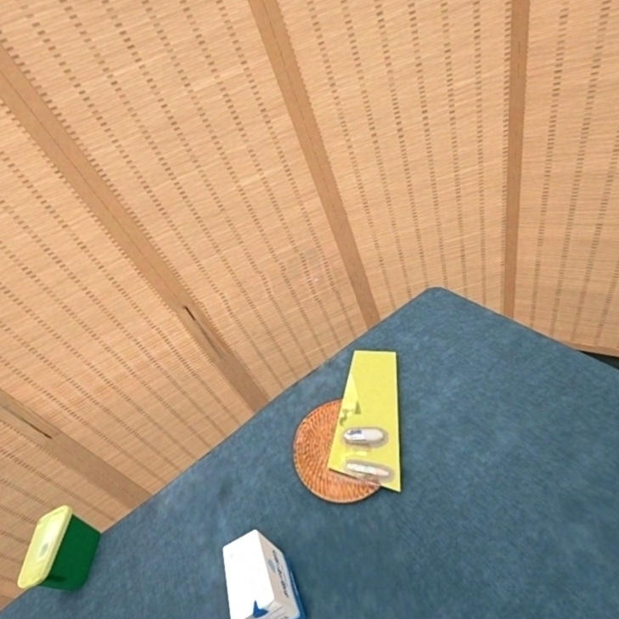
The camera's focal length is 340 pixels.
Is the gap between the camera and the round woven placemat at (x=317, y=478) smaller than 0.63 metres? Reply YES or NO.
YES
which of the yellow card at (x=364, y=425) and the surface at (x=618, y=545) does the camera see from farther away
yellow card at (x=364, y=425)
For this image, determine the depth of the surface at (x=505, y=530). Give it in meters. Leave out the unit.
0.383
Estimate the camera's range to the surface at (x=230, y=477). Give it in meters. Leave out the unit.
0.523
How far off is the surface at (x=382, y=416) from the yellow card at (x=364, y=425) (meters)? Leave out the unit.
0.031
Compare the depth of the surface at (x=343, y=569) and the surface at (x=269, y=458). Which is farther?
surface at (x=269, y=458)
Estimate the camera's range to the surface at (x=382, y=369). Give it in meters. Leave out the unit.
0.583
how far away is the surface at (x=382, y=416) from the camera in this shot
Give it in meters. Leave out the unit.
0.517
